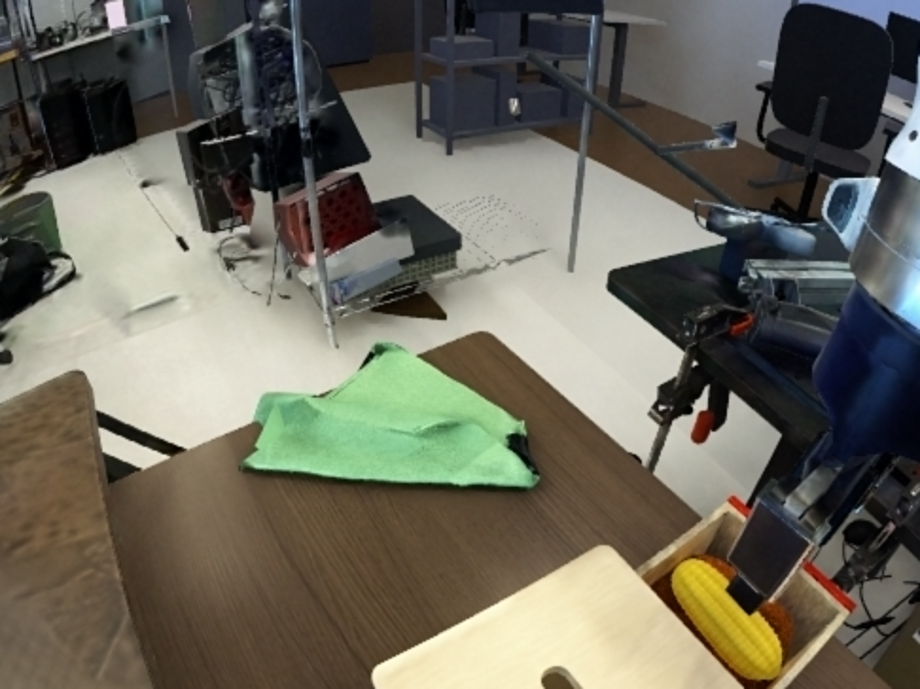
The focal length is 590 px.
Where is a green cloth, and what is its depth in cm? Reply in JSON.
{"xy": [370, 434], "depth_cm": 50.5}
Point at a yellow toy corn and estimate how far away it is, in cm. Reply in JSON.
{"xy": [697, 580], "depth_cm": 32.4}
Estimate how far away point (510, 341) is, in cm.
180.7
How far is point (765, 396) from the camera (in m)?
0.526
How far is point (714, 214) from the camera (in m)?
0.637
